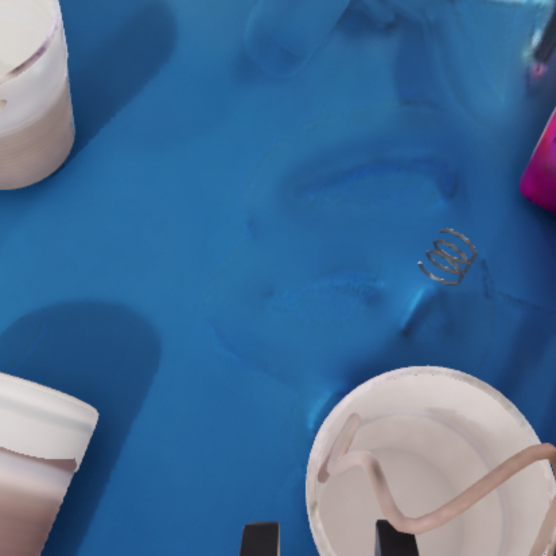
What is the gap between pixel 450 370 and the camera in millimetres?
217

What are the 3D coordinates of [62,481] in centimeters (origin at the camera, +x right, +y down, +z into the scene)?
(-6.8, 6.4, 23.8)

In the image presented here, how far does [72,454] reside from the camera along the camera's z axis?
23.8cm

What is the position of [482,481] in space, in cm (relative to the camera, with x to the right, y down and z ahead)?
(4.5, 4.5, 16.1)

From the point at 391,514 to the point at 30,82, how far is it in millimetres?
193

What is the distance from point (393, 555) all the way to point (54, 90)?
210 mm

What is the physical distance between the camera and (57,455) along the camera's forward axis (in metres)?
0.232

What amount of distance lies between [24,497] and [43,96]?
14.2cm

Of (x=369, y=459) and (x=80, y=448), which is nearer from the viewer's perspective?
(x=369, y=459)

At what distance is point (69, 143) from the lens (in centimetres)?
32.3

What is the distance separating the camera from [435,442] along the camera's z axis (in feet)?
0.846

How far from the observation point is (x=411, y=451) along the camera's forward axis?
27.3 centimetres

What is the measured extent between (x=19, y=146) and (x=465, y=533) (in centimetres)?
22.1

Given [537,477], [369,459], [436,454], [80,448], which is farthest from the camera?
[436,454]

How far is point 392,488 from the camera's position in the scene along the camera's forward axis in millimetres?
267

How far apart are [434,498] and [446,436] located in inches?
1.20

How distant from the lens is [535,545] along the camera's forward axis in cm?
19.8

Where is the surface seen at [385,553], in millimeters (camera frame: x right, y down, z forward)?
(23, 60, 160)

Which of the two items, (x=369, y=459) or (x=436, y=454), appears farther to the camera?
(x=436, y=454)

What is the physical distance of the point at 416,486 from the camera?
0.268m

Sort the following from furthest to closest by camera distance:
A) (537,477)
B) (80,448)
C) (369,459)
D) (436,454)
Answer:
(436,454) → (80,448) → (537,477) → (369,459)
